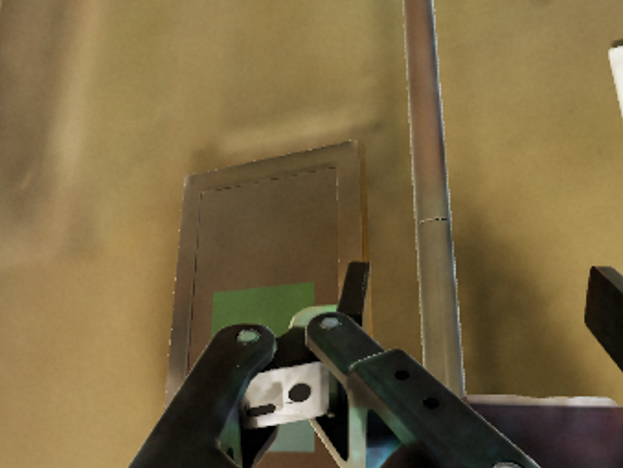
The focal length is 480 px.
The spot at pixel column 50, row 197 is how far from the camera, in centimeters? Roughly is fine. Approximately 70 cm
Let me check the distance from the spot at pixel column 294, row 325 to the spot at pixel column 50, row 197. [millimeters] Approximately 673 mm
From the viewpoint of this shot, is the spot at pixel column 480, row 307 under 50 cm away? Yes
